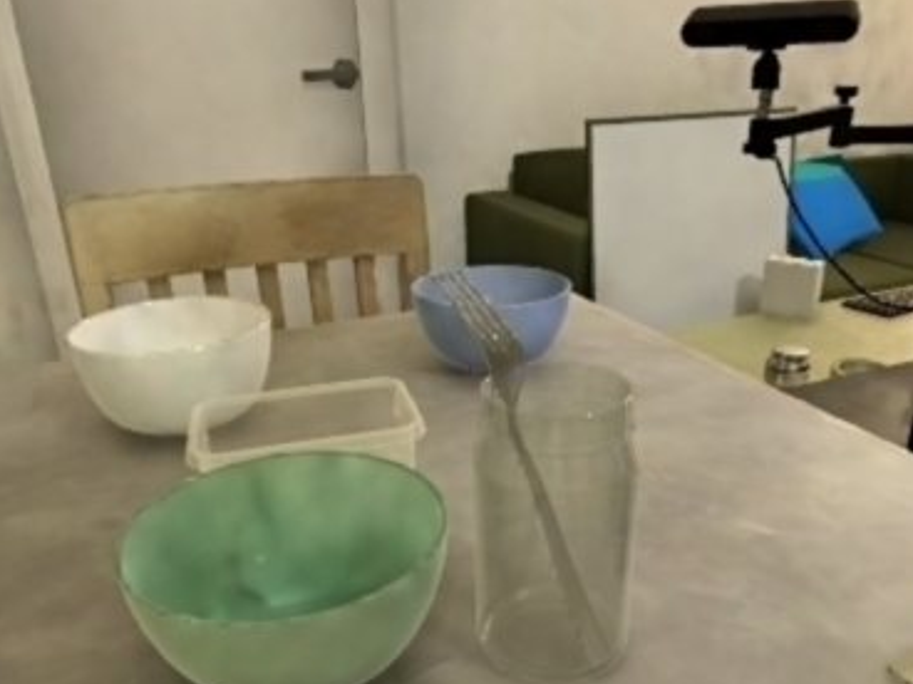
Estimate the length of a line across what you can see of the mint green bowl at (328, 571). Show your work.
Actual size ≈ 14.1 cm
Edge pixels: (119, 579), (438, 579)
Apparent size = 438 - 119 = 319 px
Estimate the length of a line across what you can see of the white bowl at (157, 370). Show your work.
Actual size ≈ 13.9 cm
Edge pixels: (79, 374), (269, 358)
Apparent size = √((269 - 79)² + (374 - 358)²) = 191 px
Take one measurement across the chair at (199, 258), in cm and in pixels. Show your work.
Actual size ≈ 41.3 cm
Edge pixels: (72, 267), (428, 243)
Apparent size = √((428 - 72)² + (267 - 243)²) = 357 px
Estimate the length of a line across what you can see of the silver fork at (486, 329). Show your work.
Actual size ≈ 5.9 cm
Edge pixels: (458, 280), (521, 389)
Apparent size = √((521 - 458)² + (389 - 280)²) = 126 px
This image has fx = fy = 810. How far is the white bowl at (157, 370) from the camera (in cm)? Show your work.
Distance = focal length · actual size / apparent size = 810 · 13.9 / 191 = 58.9 cm
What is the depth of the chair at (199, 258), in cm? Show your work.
Distance = focal length · actual size / apparent size = 810 · 41.3 / 357 = 93.7 cm
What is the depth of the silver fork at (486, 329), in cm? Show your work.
Distance = focal length · actual size / apparent size = 810 · 5.9 / 126 = 37.9 cm
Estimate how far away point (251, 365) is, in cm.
63.2
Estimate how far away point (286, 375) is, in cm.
76.3
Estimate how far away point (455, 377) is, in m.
0.746
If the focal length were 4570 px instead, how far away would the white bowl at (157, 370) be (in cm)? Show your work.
Distance = focal length · actual size / apparent size = 4570 · 13.9 / 191 = 332.6 cm
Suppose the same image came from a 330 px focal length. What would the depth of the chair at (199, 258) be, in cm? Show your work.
Distance = focal length · actual size / apparent size = 330 · 41.3 / 357 = 38.2 cm
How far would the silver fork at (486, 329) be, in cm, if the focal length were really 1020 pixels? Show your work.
Distance = focal length · actual size / apparent size = 1020 · 5.9 / 126 = 47.8 cm
